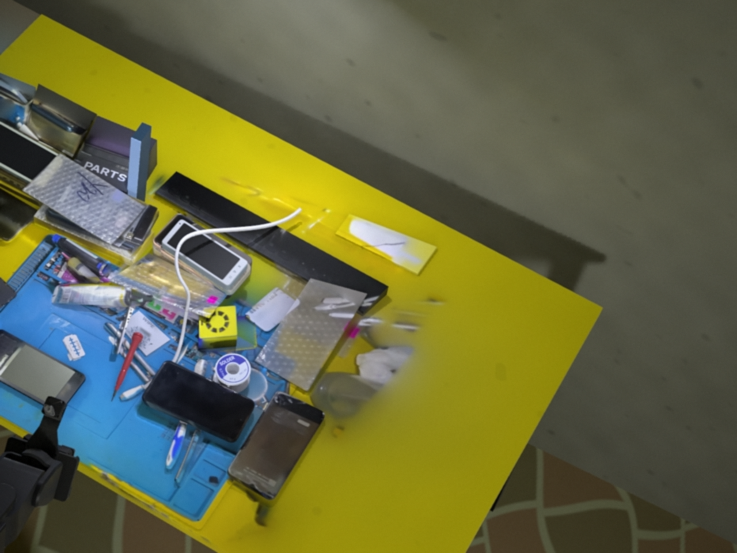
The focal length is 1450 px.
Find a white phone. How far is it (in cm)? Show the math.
Location: (193, 253)
Opposite edges: (202, 274), (222, 244)
Span in pixels = √((222 − 202)² + (274 − 244)²) = 36 px
True span ≈ 5.9 cm
Distance = focal length × true span / span in pixels = 1450 × 5.9 / 36 = 237.6 cm
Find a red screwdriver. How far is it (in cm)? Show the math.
Location: (137, 340)
Opposite edges: (111, 401), (139, 332)
Span in pixels = √((139 − 111)² + (401 − 332)²) = 74 px
True span ≈ 11.8 cm
Distance = focal length × true span / span in pixels = 1450 × 11.8 / 74 = 231.2 cm
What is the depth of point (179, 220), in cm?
236.3
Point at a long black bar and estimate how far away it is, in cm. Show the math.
Location: (302, 262)
Opposite edges: (294, 277), (313, 245)
Span in pixels = √((313 − 294)² + (277 − 245)²) = 37 px
True span ≈ 6.2 cm
Distance = focal length × true span / span in pixels = 1450 × 6.2 / 37 = 243.0 cm
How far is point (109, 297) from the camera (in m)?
2.28
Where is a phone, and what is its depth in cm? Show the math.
Location: (263, 458)
Opposite edges: (252, 429), (299, 458)
Span in pixels = √((299 − 252)² + (458 − 429)²) = 55 px
True span ≈ 8.5 cm
Distance = focal length × true span / span in pixels = 1450 × 8.5 / 55 = 224.1 cm
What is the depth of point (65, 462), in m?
1.99
